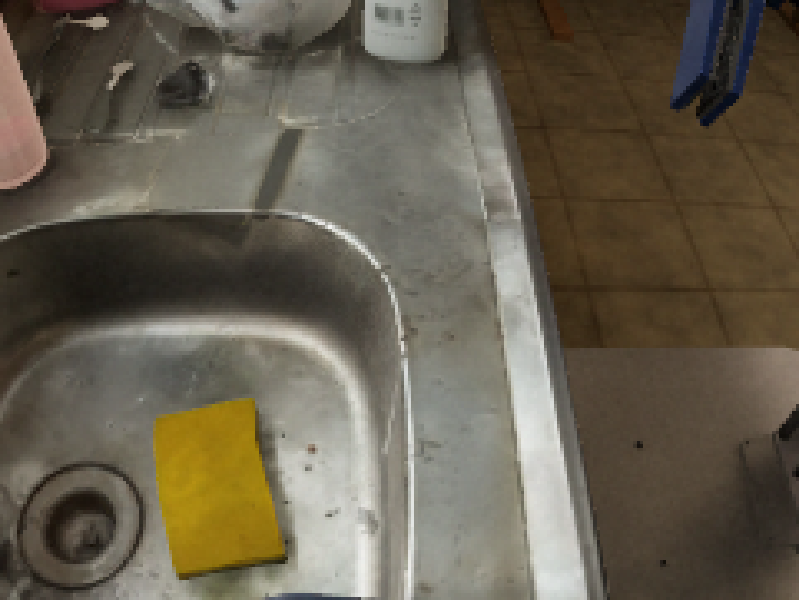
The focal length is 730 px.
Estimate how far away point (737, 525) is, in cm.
89.4
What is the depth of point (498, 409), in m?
0.382
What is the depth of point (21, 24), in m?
0.673
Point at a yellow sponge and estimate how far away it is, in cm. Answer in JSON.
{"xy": [223, 518], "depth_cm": 43.4}
